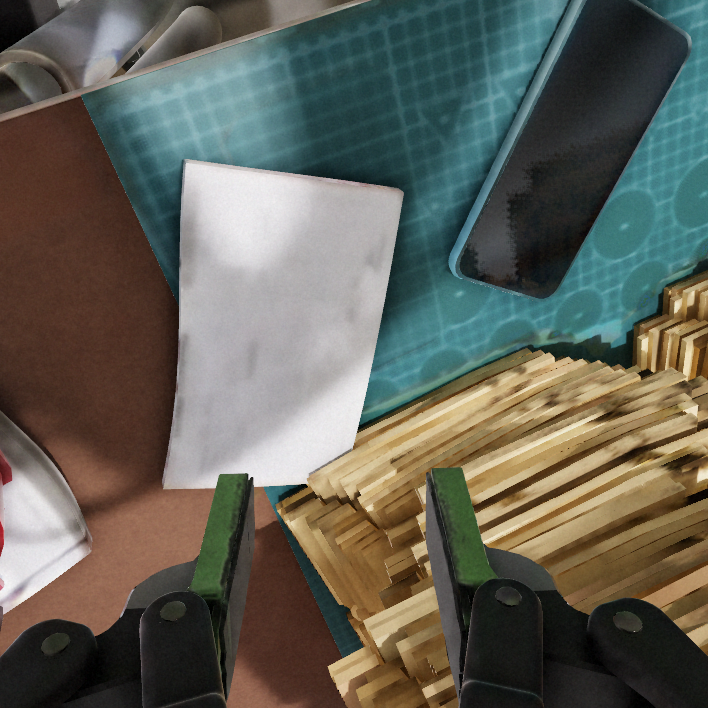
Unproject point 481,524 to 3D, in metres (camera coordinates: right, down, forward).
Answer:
(0.067, 0.090, 0.340)

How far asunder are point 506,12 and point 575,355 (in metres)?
0.23

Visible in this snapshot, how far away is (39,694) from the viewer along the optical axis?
0.322 feet

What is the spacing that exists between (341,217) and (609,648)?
262 millimetres

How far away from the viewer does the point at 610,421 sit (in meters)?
0.37

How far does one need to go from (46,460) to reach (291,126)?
0.717 feet

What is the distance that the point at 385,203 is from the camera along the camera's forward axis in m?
0.34

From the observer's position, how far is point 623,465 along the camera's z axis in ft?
1.14

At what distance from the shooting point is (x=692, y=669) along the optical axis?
99 millimetres

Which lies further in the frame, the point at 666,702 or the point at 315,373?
the point at 315,373

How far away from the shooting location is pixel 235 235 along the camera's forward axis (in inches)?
12.57

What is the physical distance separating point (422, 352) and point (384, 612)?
16.2 cm

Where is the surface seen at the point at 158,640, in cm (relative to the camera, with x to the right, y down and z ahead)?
(-3.2, 4.7, 10.7)

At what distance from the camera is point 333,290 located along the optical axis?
13.81 inches

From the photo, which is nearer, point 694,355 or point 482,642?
point 482,642

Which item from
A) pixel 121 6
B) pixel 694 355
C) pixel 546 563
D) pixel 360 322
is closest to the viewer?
pixel 546 563

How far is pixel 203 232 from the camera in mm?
314
